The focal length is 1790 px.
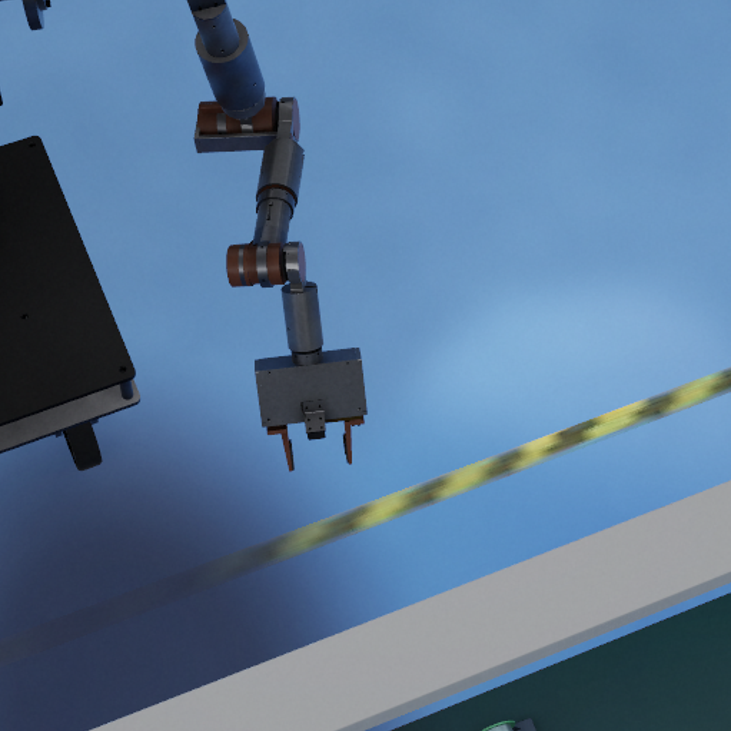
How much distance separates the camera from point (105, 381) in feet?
9.551

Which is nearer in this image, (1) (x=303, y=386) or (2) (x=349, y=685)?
(2) (x=349, y=685)

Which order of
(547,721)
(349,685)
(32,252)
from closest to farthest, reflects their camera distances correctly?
(349,685) → (547,721) → (32,252)

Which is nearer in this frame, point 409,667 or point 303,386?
point 409,667

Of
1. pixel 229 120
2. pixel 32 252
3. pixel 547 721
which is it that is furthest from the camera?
pixel 32 252

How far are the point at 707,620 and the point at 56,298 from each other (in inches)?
48.79

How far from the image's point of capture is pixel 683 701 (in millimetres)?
2289

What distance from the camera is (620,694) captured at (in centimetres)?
229.2

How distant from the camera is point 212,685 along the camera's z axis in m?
1.344

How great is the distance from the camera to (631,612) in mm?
1381

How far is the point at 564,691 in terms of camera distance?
229.2 centimetres

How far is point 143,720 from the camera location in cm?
133.0

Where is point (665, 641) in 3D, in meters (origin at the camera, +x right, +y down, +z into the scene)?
(0.389, 0.358, 2.327)

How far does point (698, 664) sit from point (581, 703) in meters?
0.163

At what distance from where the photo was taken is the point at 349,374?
2396 mm

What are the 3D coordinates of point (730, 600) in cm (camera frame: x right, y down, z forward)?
(47.9, 30.8, 235.6)

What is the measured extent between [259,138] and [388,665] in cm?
131.1

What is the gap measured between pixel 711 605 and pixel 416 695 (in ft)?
3.582

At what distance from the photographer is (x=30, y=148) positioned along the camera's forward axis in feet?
10.254

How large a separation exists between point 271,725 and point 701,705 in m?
1.091

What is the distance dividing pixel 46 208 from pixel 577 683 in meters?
1.312

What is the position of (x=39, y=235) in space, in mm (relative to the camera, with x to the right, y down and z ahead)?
(-557, -222, 3041)
